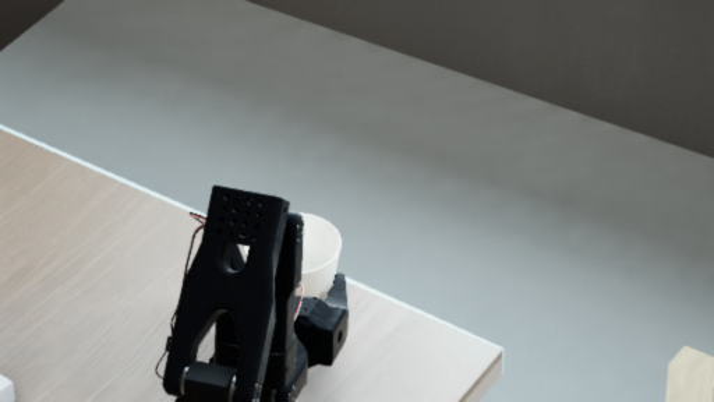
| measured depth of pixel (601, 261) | 2.22m |
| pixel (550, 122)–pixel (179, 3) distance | 0.43m |
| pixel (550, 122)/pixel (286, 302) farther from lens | Pixel (550, 122) |
